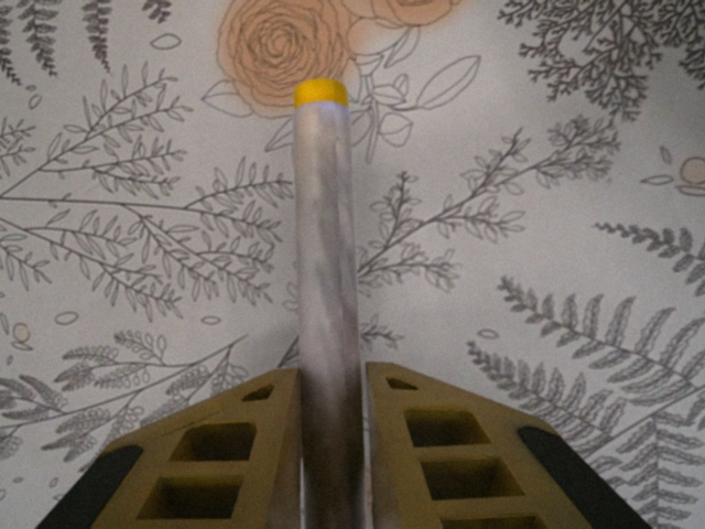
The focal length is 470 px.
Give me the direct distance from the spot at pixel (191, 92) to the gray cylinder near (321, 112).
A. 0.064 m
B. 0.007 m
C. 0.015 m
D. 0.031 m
A
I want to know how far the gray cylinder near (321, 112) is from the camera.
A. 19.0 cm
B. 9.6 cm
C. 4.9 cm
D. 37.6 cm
B
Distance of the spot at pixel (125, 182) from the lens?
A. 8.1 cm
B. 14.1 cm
B
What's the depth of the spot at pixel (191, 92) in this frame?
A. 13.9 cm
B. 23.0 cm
A
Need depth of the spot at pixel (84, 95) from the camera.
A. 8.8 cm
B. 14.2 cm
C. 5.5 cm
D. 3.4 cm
B
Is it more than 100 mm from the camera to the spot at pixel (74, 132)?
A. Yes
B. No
A
